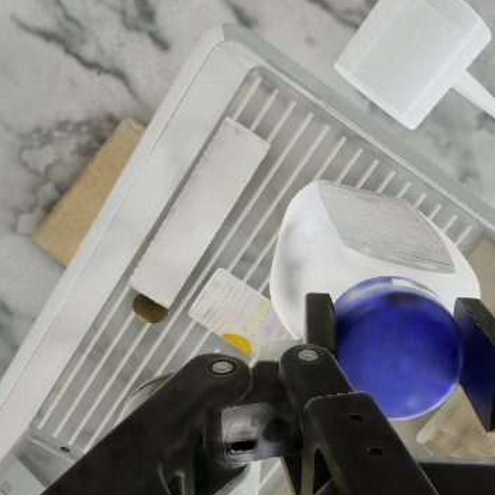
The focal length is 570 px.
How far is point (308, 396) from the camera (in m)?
0.108
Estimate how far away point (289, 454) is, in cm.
12.6
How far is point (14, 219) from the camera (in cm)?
29.1
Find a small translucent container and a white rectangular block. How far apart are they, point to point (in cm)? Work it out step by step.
Small translucent container: at (423, 45), depth ~ 21.9 cm
White rectangular block: at (161, 270), depth ~ 27.7 cm
Gap in the image plane ~ 14.2 cm
Depth gap = 27.7 - 21.9 = 5.8 cm
Distance = sqrt(gap in the image plane**2 + depth gap**2) = sqrt(14.2**2 + 5.8**2) = 15.3 cm
